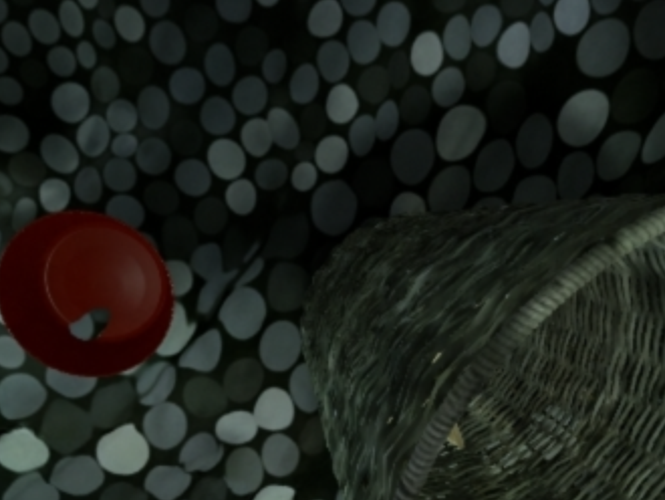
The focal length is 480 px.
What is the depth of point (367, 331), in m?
0.253
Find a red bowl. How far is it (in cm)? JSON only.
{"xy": [97, 251], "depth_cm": 37.0}
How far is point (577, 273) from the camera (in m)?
0.152
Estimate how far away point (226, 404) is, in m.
0.426
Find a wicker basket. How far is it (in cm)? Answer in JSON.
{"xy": [369, 345], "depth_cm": 24.4}
